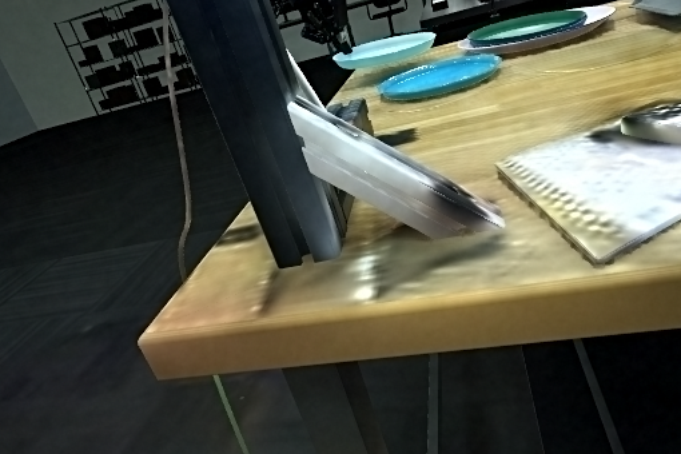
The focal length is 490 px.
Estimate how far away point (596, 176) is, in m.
0.31
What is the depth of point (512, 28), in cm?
89.0
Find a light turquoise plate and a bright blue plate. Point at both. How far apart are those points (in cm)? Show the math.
Light turquoise plate: at (402, 43), depth ≈ 94.4 cm
Bright blue plate: at (466, 66), depth ≈ 75.0 cm
Gap in the image plane ≈ 12.5 cm
Depth gap = 94.4 − 75.0 = 19.4 cm
Straight-line distance = √(gap in the image plane² + depth gap²) = √(12.5² + 19.4²) = 23.1 cm
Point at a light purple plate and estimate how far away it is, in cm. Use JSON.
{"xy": [593, 16], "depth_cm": 81.4}
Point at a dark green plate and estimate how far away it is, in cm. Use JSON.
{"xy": [522, 26], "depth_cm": 88.6}
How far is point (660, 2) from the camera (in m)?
0.71
